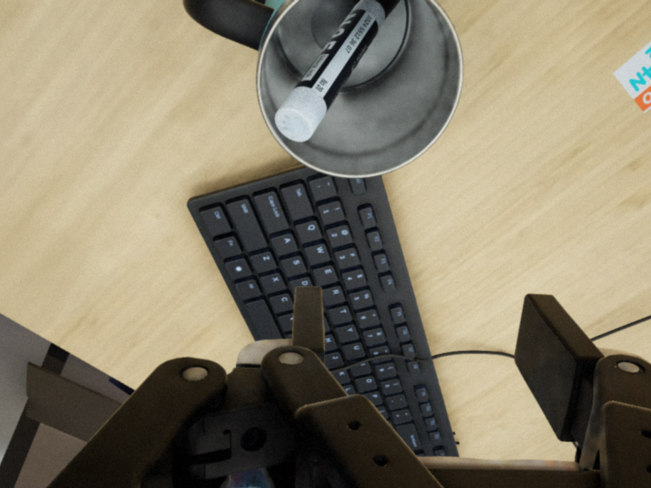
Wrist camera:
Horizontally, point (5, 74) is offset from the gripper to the left.
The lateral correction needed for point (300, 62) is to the left.
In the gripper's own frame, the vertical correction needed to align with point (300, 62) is 6 cm up.
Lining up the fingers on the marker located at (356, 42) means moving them 1 cm left and 7 cm up.
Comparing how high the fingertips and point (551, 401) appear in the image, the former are higher.
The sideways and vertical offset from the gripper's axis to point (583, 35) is 13 cm right and 7 cm up.
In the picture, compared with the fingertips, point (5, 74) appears higher.
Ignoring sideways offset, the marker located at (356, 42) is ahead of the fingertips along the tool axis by 16 cm.
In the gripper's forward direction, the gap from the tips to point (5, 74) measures 23 cm.
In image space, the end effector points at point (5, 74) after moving up.
